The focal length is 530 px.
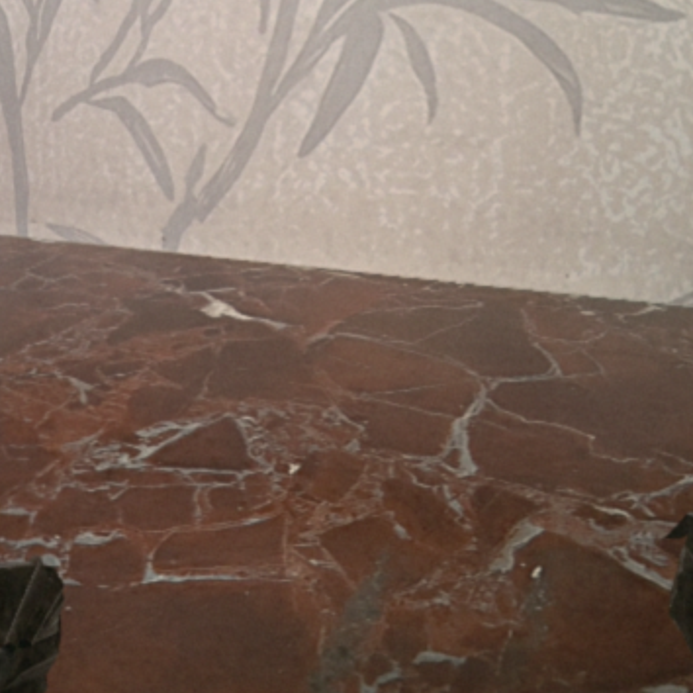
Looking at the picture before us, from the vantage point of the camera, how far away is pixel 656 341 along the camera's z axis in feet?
1.065

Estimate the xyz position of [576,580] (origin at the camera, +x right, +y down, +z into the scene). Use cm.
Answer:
(7.8, 8.2, 16.0)

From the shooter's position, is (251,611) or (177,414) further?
(177,414)

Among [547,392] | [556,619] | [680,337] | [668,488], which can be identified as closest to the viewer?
[556,619]

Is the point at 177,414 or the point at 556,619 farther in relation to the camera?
the point at 177,414

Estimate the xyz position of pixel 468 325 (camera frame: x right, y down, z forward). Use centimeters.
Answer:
(8.0, -1.2, 34.1)

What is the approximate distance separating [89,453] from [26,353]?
4.34 inches

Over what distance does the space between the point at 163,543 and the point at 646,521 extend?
18.1cm

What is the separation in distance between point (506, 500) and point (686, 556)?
0.440ft

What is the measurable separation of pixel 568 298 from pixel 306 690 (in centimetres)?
34.6

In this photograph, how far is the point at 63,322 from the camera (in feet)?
1.026

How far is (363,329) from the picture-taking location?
33.0cm

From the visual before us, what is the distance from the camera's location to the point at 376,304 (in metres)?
0.367

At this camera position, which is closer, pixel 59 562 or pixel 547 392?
pixel 59 562

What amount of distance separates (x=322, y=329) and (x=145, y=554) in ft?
0.628

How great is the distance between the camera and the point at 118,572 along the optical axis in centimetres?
15.4

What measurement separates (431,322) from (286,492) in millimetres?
180

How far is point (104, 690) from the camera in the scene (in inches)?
4.54

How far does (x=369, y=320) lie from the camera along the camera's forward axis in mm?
343

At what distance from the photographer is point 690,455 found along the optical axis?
8.51 inches

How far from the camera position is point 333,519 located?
0.187m

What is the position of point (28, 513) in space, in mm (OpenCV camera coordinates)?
(-117, 67, 169)

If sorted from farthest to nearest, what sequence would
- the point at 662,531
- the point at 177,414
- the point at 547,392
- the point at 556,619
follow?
the point at 547,392 → the point at 177,414 → the point at 662,531 → the point at 556,619
